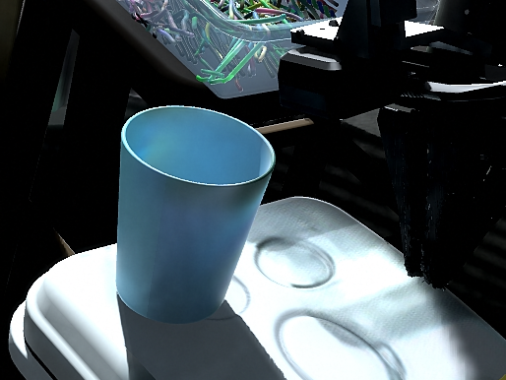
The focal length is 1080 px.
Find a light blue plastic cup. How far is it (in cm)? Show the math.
Position in the image: (196, 177)
Endpoints: (191, 322), (199, 108)
Size in the image = sqrt((199 - 191)^2 + (322 - 108)^2) = 214 px
Real size: about 10.7 cm
Depth = focal length * real size / size in the image = 1080 * 10.7 / 214 = 54.0 cm
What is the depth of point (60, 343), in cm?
52.7
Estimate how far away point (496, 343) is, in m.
0.59
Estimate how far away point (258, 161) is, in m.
0.54
